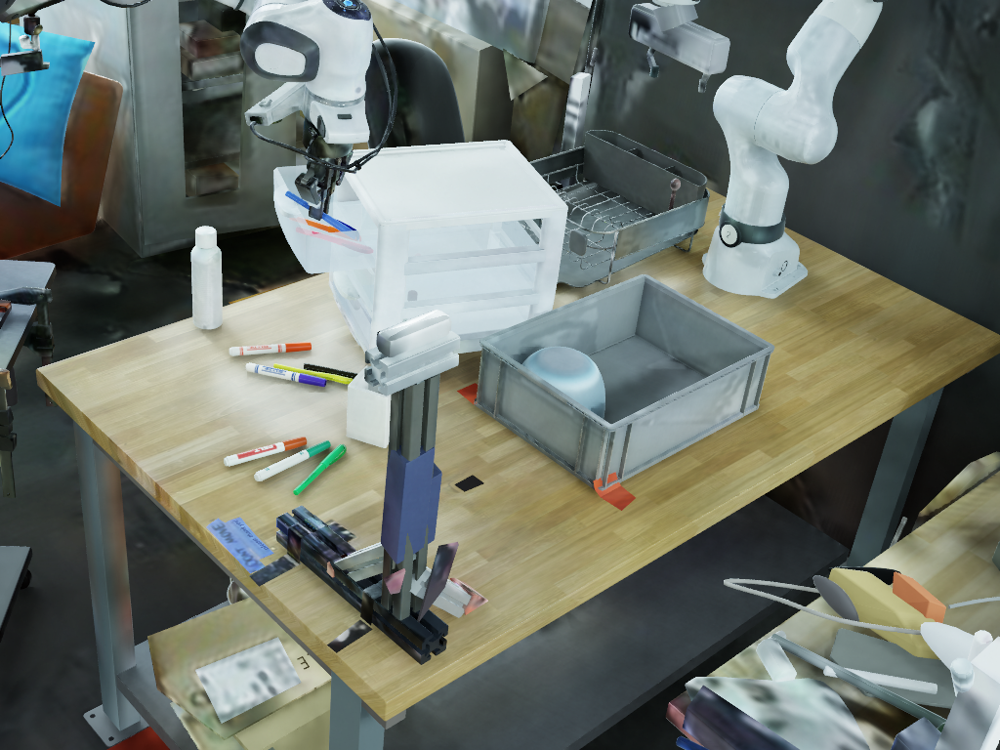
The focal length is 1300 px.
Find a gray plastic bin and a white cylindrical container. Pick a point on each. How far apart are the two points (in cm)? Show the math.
Gray plastic bin: at (631, 336), depth: about 233.9 cm
White cylindrical container: at (210, 276), depth: about 217.8 cm
Gap in the image plane: about 72.8 cm
Depth gap = 233.9 - 217.8 = 16.1 cm
Straight-line distance = sqrt(gap in the image plane^2 + depth gap^2) = sqrt(72.8^2 + 16.1^2) = 74.6 cm
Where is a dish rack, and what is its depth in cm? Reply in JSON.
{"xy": [549, 165], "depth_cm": 270.2}
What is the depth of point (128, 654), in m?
2.357
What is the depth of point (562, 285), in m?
2.486
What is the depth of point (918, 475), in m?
2.807
